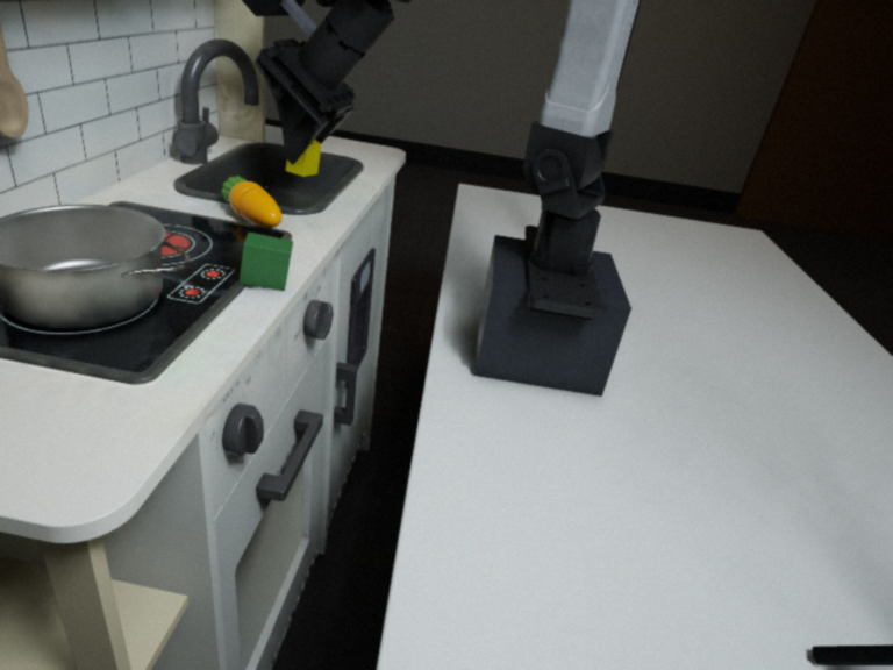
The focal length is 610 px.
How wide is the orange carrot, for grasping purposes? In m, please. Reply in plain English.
About 0.036 meters across.

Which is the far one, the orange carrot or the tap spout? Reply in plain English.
It would be the tap spout.

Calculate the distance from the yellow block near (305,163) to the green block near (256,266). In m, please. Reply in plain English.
It comes to 0.279 meters.

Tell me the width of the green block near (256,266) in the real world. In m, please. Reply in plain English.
I'd estimate 0.039 meters.

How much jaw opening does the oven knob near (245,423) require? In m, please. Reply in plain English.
Approximately 0.031 meters.

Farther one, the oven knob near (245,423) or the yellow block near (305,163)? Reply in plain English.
It would be the yellow block.

